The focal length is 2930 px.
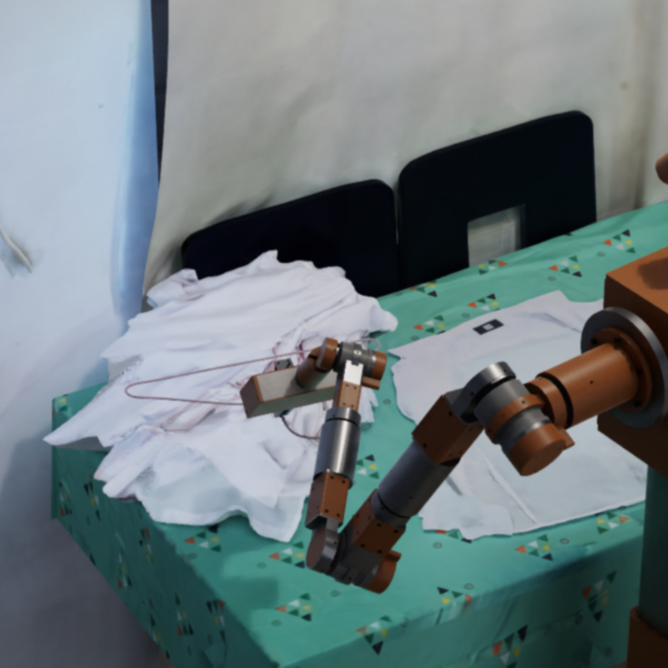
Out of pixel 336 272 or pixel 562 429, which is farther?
pixel 336 272

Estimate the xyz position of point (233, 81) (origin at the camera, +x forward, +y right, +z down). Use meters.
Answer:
(4.797, -0.164, -0.413)

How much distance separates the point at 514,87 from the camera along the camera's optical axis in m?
5.15

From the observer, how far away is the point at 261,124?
488.8 cm

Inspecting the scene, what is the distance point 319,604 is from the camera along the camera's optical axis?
443.0 centimetres

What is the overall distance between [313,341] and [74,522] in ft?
1.74

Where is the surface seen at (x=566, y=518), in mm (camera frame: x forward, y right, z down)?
(4600, 364, 288)

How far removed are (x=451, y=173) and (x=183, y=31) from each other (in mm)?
671

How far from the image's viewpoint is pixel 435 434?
388.4 centimetres

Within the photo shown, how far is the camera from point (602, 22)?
517.2 centimetres

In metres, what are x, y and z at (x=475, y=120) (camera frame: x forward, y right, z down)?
(5.153, 0.248, -0.374)

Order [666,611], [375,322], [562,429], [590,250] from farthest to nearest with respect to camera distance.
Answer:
[590,250] > [375,322] > [666,611] > [562,429]

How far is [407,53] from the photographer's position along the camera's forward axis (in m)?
4.97

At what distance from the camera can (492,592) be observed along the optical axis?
446.6 cm

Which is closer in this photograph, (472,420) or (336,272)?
(472,420)

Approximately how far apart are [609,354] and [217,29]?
3.737ft

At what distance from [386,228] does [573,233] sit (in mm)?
398

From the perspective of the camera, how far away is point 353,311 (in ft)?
15.84

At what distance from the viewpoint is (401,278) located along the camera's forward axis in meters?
5.17

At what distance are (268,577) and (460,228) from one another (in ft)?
3.15

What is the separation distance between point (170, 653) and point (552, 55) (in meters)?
1.28

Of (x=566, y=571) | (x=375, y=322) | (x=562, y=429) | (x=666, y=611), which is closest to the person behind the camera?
(x=562, y=429)

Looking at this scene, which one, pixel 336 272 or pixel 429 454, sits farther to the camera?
pixel 336 272
